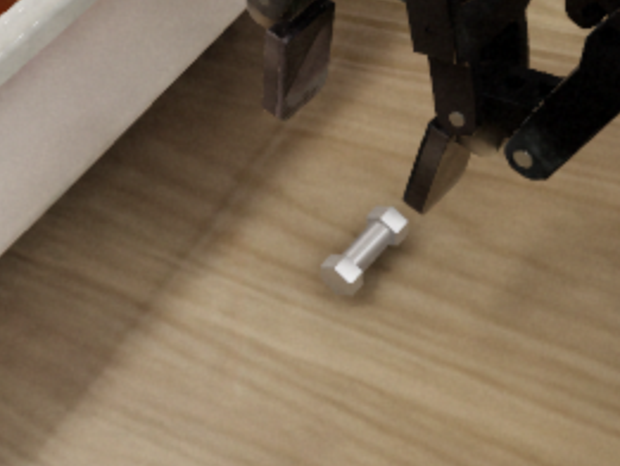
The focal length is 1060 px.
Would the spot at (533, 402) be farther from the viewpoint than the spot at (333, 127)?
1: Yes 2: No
2

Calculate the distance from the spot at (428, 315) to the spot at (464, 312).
11 mm

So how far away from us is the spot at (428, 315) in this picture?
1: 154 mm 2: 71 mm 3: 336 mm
3

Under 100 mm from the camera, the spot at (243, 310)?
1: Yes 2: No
2

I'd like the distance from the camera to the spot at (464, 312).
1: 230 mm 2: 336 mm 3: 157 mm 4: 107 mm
2

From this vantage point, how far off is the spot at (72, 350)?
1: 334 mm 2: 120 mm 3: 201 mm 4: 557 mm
1

